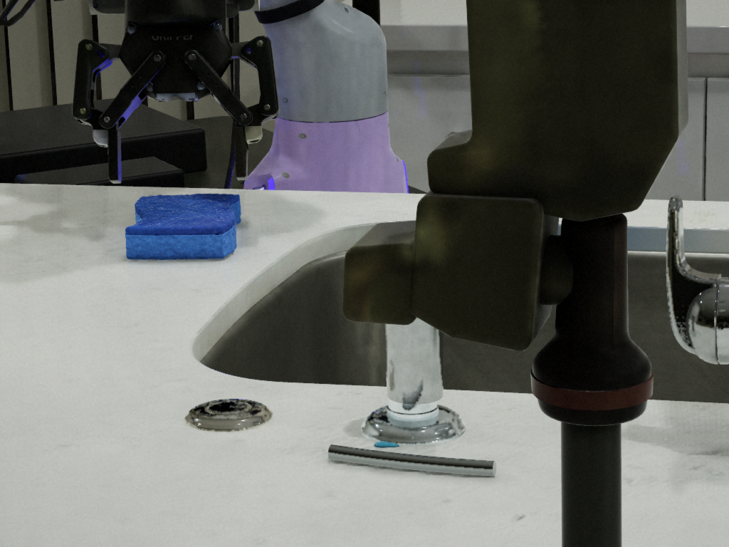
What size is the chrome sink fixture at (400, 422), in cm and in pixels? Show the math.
Real size ≈ 5.2 cm
Endpoints: (364, 420), (465, 426)
Size in the image = √((465 − 364)² + (426 − 420)²) = 101 px
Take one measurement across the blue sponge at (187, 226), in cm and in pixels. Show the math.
Real size ≈ 7.7 cm
Endpoints: (128, 226), (236, 226)
Size in the image = 236 − 128 = 108 px
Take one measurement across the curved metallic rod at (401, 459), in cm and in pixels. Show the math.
Real size ≈ 8.7 cm
Endpoints: (328, 452), (496, 469)
Size in the image = √((496 − 328)² + (469 − 452)²) = 169 px
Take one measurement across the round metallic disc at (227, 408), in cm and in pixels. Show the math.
Real size ≈ 2.3 cm
Endpoints: (207, 408), (249, 408)
Size in the image = 249 − 207 = 42 px
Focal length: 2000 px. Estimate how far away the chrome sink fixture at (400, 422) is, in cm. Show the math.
Distance = focal length × real size / size in the image = 2000 × 5.2 / 101 = 103.0 cm
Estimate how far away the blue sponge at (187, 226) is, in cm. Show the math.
Distance = focal length × real size / size in the image = 2000 × 7.7 / 108 = 142.6 cm
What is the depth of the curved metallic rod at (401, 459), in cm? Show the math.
Distance = focal length × real size / size in the image = 2000 × 8.7 / 169 = 103.0 cm
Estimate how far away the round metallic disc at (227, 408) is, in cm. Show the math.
Distance = focal length × real size / size in the image = 2000 × 2.3 / 42 = 109.5 cm
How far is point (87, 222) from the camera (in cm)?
153.9
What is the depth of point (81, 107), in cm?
145.4
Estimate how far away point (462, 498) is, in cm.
94.5
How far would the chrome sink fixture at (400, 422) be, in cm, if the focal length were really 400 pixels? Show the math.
Distance = focal length × real size / size in the image = 400 × 5.2 / 101 = 20.6 cm
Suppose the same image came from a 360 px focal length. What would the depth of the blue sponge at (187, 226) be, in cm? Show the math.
Distance = focal length × real size / size in the image = 360 × 7.7 / 108 = 25.7 cm
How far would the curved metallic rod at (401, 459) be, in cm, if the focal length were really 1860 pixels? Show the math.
Distance = focal length × real size / size in the image = 1860 × 8.7 / 169 = 95.8 cm
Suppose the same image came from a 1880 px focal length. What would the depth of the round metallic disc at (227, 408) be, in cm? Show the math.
Distance = focal length × real size / size in the image = 1880 × 2.3 / 42 = 103.0 cm
